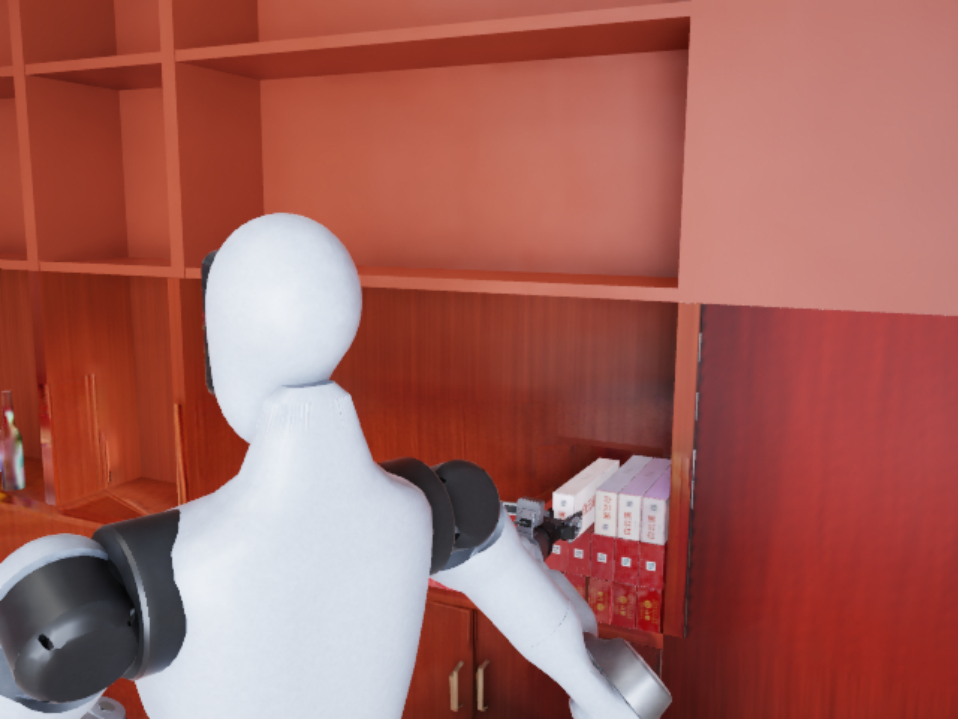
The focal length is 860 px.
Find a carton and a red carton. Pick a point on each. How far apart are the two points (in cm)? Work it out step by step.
Carton: at (651, 525), depth: about 165.8 cm
Red carton: at (656, 557), depth: about 166.3 cm
Offset across the image: about 6.5 cm
Depth offset = 166.3 - 165.8 = 0.5 cm
Total distance = sqrt(offset across the image^2 + depth offset^2) = sqrt(6.5^2 + 0.5^2) = 6.5 cm
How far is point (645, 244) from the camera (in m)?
1.90
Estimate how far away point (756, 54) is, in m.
1.47
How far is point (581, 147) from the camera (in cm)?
192.9
